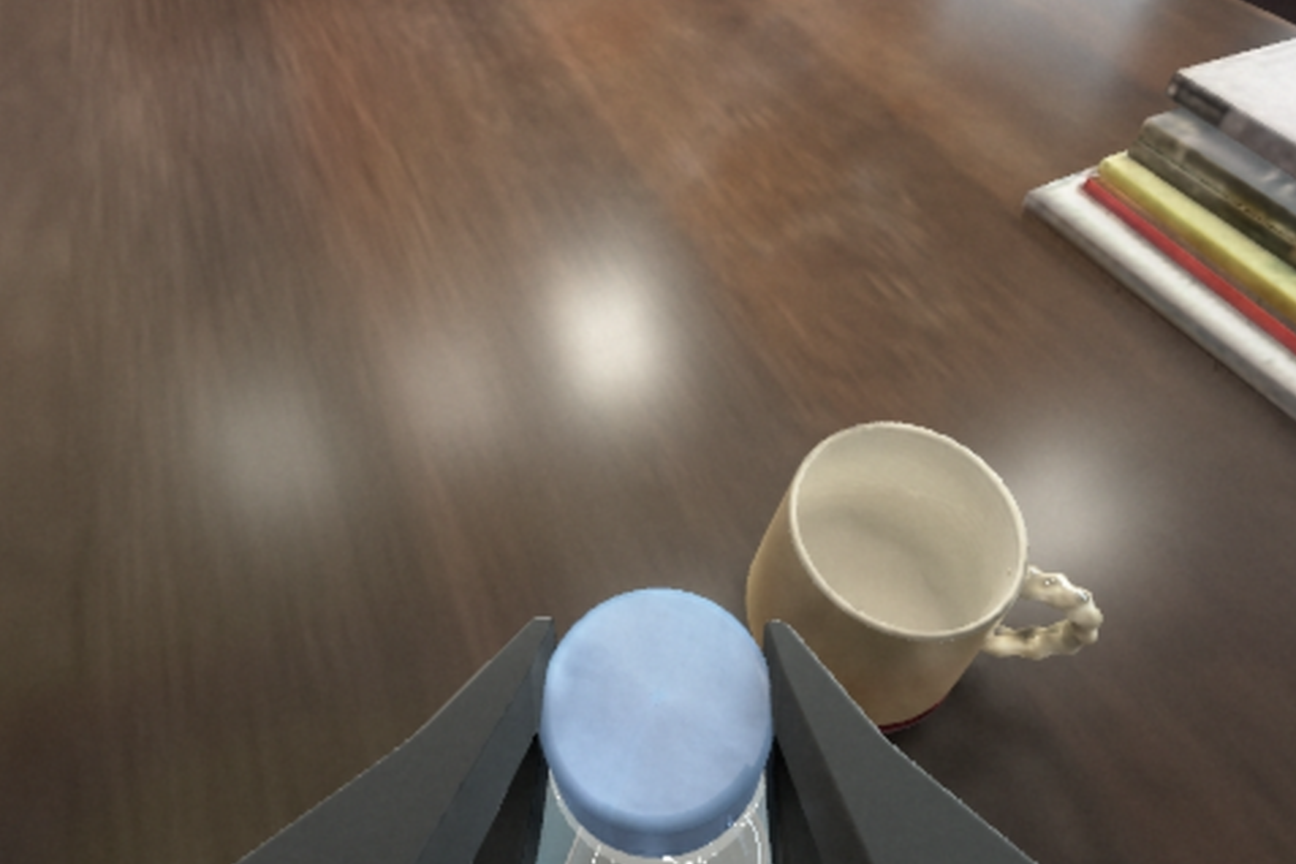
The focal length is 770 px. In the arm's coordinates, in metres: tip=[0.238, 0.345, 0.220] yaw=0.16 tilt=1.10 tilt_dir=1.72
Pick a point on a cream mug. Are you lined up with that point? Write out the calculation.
Cream mug: at (916, 607)
Going straight down, the gripper lands at: (662, 828)
Error right in the image ≈ 0.107 m
Error up in the image ≈ 0.094 m
Image right, in the arm's axes = (cos(yaw), sin(yaw)) = (cos(0.16), sin(0.16)) = (0.987, 0.159)
Image up, in the arm's axes = (-sin(yaw), cos(yaw)) = (-0.159, 0.987)
Move = error right · image right + error up · image up = 0.107 · (0.987, 0.159) + 0.094 · (-0.159, 0.987) = (0.091, 0.110) m
Target = tip + move = (0.238, 0.345) + (0.091, 0.110) = (0.329, 0.455) m
Distance to move = √(0.091² + 0.110²) = 0.143 m
Lined up (within 0.02 m)? 0.143 ≥ 0.02, so no
